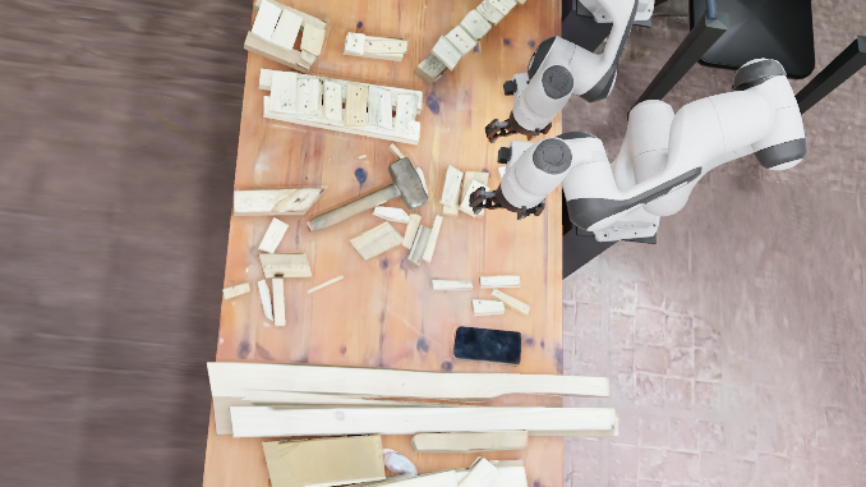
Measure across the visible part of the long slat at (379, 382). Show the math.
Actual span ~ 88.0 cm
Edges: (209, 380), (609, 385)
Apparent span = sqrt((609 - 209)**2 + (385 - 380)**2) = 400 px
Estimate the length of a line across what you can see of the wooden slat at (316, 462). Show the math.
Actual span ~ 23.8 cm
Edges: (267, 467), (382, 456)
Apparent span = sqrt((382 - 267)**2 + (467 - 456)**2) = 116 px
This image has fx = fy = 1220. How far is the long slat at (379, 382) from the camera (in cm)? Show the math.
Distance = focal length * actual span / apparent span = 1220 * 88.0 / 400 = 268.4 cm
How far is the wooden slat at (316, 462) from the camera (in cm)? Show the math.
Distance = focal length * actual span / apparent span = 1220 * 23.8 / 116 = 250.3 cm
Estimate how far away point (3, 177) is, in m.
3.272
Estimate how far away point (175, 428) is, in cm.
319.2
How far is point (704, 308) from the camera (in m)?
3.800
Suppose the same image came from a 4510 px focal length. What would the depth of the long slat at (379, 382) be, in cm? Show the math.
Distance = focal length * actual span / apparent span = 4510 * 88.0 / 400 = 992.2 cm
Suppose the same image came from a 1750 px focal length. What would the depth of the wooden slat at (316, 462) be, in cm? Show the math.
Distance = focal length * actual span / apparent span = 1750 * 23.8 / 116 = 359.1 cm
